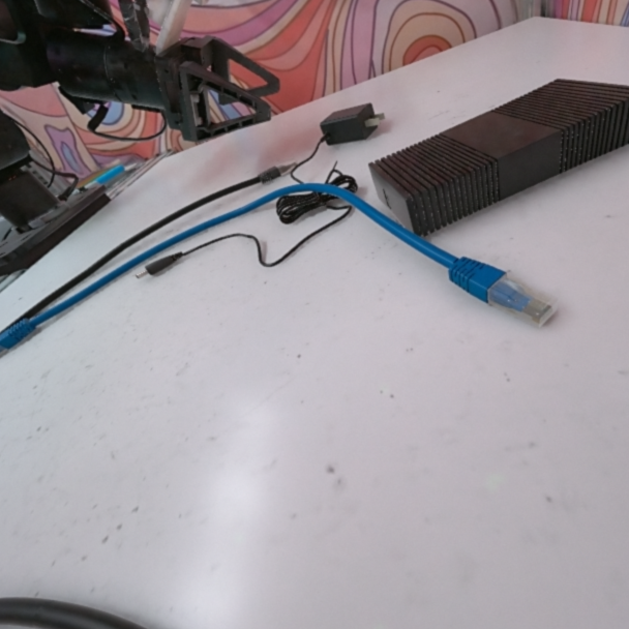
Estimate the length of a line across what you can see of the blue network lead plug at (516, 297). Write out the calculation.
Real size ≈ 4.3 cm
Edges: (452, 265), (551, 315)
Size in pixels = √((551 - 452)² + (315 - 265)²) = 111 px
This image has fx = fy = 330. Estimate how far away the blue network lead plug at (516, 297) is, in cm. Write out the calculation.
Depth = focal length · real size / size in pixels = 330 · 4.3 / 111 = 12.8 cm
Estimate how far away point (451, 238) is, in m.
0.176
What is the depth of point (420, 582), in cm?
8.1
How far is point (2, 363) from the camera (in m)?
0.236
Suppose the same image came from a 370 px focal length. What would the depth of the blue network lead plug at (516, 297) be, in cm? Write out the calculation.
Depth = focal length · real size / size in pixels = 370 · 4.3 / 111 = 14.3 cm
